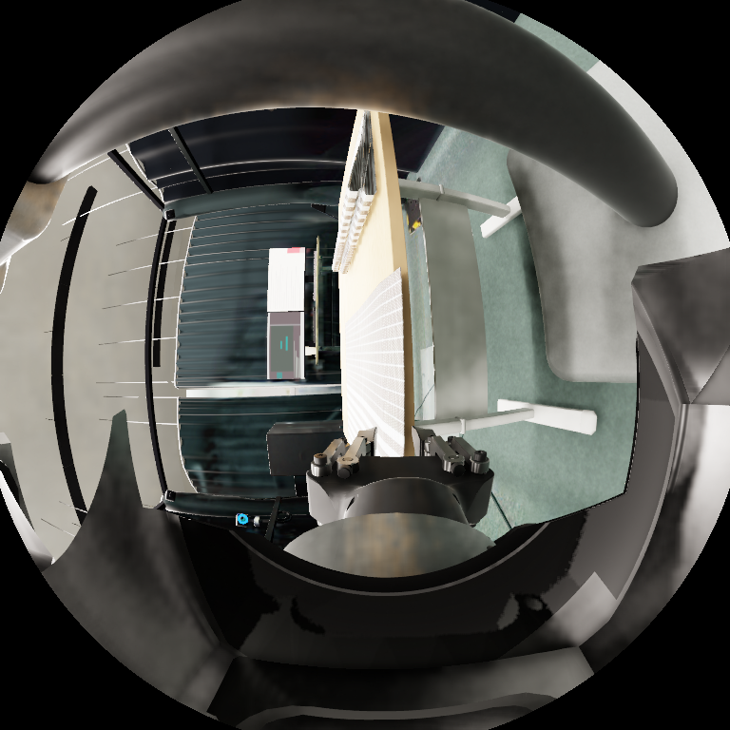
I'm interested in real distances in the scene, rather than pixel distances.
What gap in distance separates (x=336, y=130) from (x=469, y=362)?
5.046 feet

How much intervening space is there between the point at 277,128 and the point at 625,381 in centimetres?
189.4

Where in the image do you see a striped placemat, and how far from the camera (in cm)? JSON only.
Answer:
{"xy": [382, 393], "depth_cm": 28.6}

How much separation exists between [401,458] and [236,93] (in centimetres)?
25.8

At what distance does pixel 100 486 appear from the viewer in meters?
0.008

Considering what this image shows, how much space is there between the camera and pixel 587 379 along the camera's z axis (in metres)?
0.348

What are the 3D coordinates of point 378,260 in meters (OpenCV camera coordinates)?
(0.017, -0.129, 0.312)

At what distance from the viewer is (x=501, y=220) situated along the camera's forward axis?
2.642 ft

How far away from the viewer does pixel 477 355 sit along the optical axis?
2.413 ft

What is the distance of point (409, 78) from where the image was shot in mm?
95

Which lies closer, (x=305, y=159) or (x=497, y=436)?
(x=497, y=436)

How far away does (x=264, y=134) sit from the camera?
3.674 feet

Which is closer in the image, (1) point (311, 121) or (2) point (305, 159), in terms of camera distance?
(1) point (311, 121)

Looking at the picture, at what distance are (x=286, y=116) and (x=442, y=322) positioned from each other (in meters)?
1.476

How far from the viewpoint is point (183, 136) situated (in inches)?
36.21

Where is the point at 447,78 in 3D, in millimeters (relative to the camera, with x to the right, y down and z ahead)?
(52, -183, 91)

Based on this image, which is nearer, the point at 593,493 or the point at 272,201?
the point at 593,493

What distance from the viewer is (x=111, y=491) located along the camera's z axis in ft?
0.030
